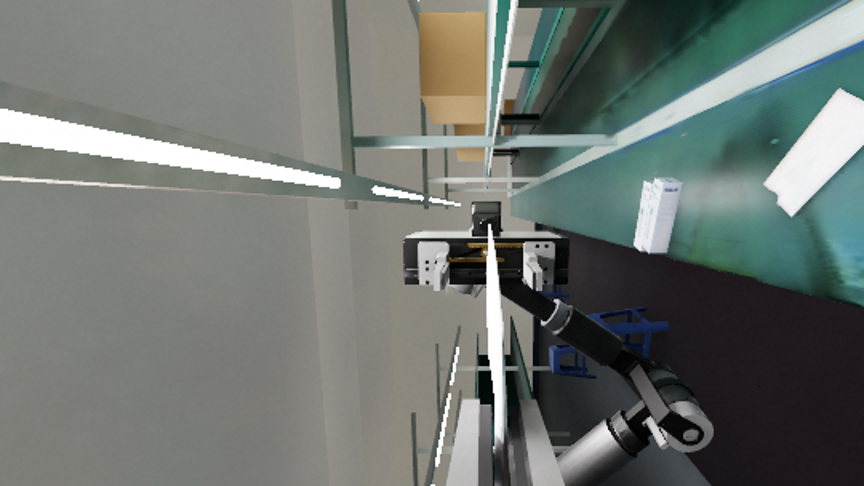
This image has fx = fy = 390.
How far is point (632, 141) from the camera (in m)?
1.179
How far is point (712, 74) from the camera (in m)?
0.771
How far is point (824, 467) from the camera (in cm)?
135.3
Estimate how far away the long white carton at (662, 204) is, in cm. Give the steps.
True span ≈ 18.1 cm
Edge pixels: (652, 252), (669, 177)
Span in the image = √((669 − 652)² + (252 − 177)²) = 77 px
Distance from the camera = focal length × true span / span in the image = 390 × 18.1 / 77 = 91.7 cm
